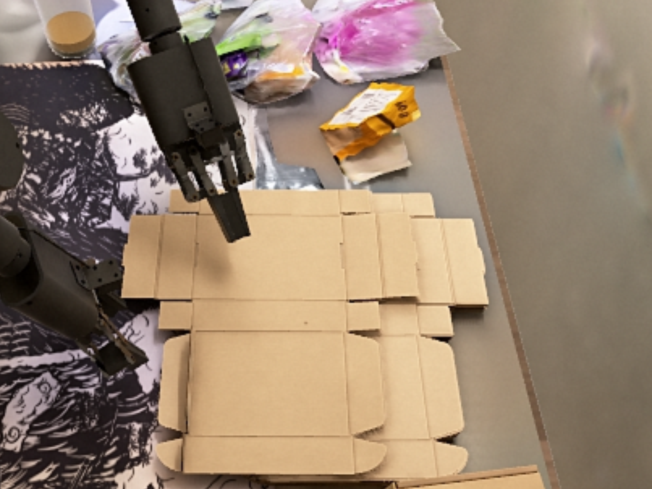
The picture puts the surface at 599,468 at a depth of 53.2 inches.
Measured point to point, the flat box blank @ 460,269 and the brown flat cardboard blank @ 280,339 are 9.3 inches apart.
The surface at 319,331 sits 32.6 inches from the camera.
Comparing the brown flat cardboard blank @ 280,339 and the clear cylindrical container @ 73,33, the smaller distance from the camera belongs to the brown flat cardboard blank.
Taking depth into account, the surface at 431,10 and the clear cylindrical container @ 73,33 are 20.6 inches apart.
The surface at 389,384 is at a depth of 31.7 inches.
